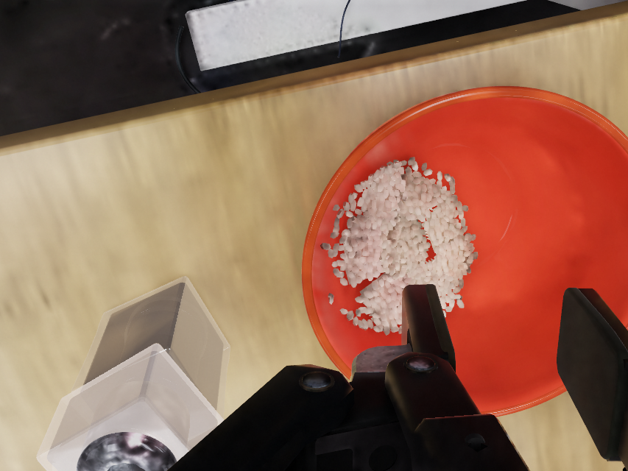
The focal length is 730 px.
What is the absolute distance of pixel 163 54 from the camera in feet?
3.305

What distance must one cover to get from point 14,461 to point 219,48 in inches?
29.70

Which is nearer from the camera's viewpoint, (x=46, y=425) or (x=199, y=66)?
(x=46, y=425)

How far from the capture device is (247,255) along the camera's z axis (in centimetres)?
27.0

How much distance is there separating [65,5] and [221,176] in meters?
0.827

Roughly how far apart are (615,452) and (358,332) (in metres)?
0.116

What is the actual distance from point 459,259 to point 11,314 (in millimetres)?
165

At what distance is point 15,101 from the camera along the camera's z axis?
102.3 centimetres

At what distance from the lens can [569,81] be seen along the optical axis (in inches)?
9.85

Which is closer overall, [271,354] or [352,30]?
[271,354]

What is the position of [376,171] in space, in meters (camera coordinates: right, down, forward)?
(0.020, -0.021, 0.238)

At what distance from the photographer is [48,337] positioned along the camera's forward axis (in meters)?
0.279

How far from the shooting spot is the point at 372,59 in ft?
0.854

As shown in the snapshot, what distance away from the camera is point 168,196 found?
0.259 metres

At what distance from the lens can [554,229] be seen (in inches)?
10.08

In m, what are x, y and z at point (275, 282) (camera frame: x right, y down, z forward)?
(-0.014, 0.018, 0.275)

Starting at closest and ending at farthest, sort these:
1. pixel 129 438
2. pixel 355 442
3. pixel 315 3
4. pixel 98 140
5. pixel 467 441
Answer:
pixel 467 441 < pixel 355 442 < pixel 129 438 < pixel 98 140 < pixel 315 3

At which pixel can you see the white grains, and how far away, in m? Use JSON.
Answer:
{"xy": [386, 192], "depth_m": 0.246}
